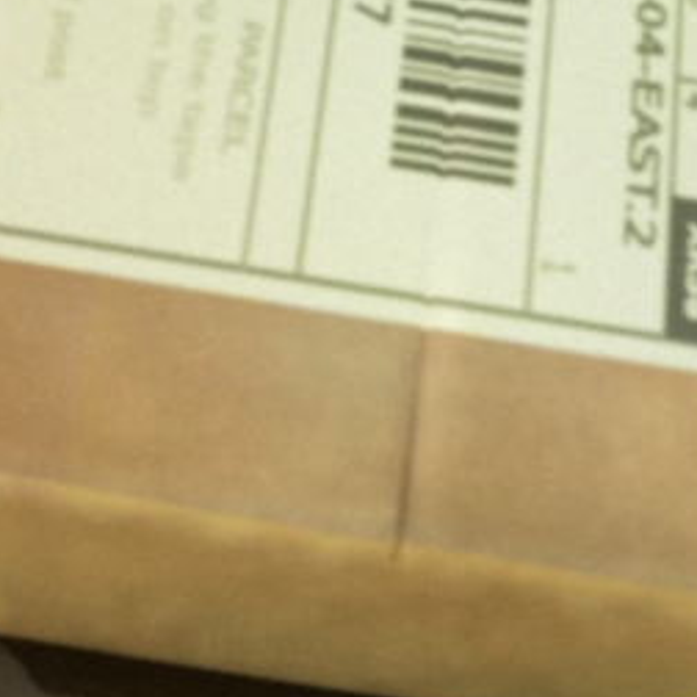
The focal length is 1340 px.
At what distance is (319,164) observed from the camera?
10.8cm

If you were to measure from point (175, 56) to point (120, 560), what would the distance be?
0.141 ft

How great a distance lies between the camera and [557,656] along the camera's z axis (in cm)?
12.9

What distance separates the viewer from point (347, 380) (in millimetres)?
102

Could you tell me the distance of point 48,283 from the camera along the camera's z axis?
101 millimetres

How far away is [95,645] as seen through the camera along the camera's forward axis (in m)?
0.175

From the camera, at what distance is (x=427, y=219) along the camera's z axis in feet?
0.353

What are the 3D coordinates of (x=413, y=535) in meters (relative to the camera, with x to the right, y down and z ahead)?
(0.005, 0.014, 0.099)

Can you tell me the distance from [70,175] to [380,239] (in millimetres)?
25

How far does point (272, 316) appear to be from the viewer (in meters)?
0.103

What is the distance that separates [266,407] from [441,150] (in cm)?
2.6

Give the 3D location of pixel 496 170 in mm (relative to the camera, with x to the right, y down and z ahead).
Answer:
(12, -14, 110)

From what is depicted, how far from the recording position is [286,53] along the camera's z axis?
111mm

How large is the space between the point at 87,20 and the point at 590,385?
50 millimetres

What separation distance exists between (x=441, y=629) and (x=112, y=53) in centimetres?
5.9

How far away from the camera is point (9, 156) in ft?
0.343

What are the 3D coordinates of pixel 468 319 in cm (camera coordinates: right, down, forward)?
(0.9, -0.2, 10.5)
